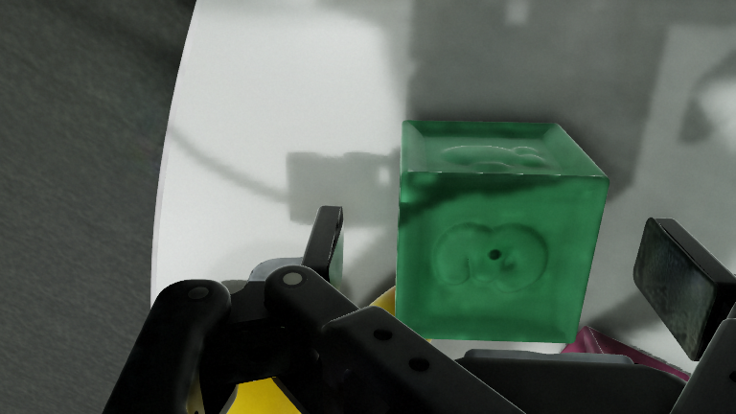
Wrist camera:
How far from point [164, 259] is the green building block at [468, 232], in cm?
About 13.1 cm, straight-line.
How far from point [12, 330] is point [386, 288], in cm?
About 128.4 cm, straight-line.
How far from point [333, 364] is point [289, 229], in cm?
About 11.9 cm, straight-line.
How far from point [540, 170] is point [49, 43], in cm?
About 100.6 cm, straight-line.
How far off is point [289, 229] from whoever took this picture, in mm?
210 mm, roughly.
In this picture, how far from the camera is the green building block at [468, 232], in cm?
I'd estimate 15.0 cm.
